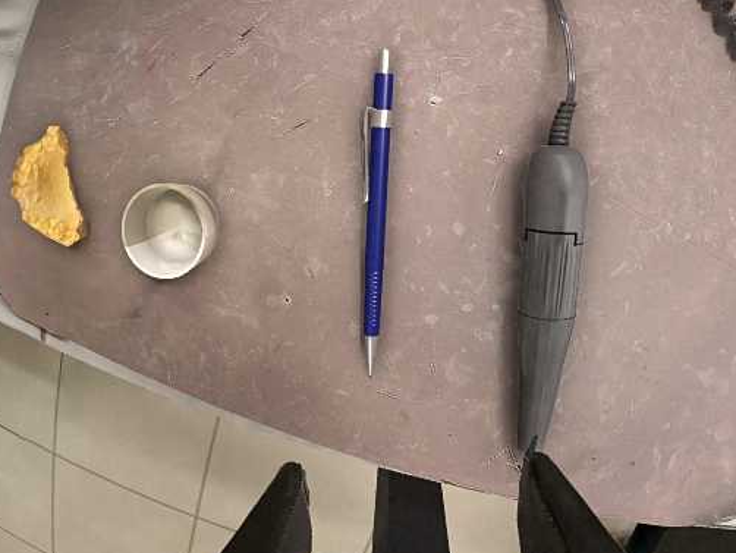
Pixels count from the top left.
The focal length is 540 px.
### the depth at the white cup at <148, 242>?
approximately 26.4 cm

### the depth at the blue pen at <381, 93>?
approximately 23.7 cm

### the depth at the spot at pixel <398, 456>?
approximately 28.4 cm

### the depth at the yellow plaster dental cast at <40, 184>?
approximately 25.7 cm

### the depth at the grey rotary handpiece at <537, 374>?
approximately 24.5 cm

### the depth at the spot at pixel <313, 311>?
approximately 27.0 cm

